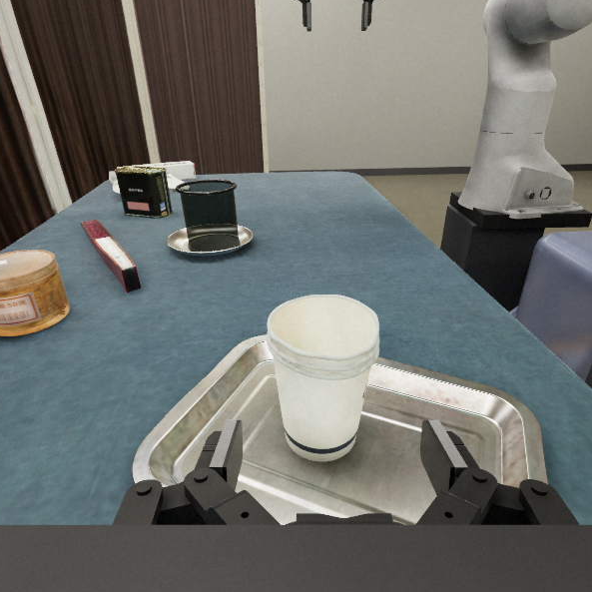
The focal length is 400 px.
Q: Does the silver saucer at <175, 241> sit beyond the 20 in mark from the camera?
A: Yes
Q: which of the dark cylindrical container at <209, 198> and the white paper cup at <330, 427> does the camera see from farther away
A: It would be the dark cylindrical container.
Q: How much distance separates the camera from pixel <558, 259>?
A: Looks like 58.0 cm.
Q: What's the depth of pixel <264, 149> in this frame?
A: Around 178.1 cm.
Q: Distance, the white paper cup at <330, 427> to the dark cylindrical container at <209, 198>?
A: Somewhere around 42.4 cm.
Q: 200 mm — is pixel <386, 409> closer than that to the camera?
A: No
